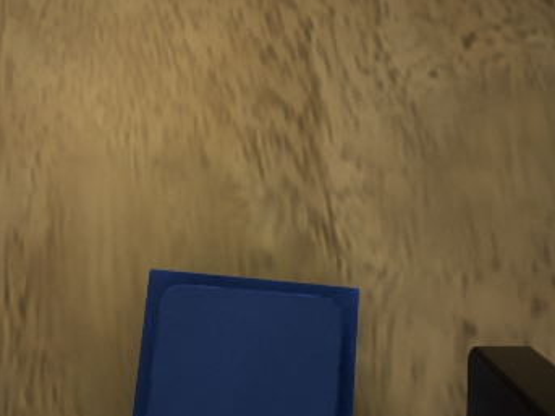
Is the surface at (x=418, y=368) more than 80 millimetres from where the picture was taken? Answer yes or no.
Yes.
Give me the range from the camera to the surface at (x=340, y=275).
171 millimetres.
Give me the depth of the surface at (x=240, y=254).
172 millimetres.
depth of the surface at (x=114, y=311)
169 millimetres.
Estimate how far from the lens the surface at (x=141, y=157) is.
177 millimetres.
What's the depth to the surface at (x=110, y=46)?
183 millimetres.
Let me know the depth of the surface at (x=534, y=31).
186 millimetres.
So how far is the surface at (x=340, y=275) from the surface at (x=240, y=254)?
20 millimetres.
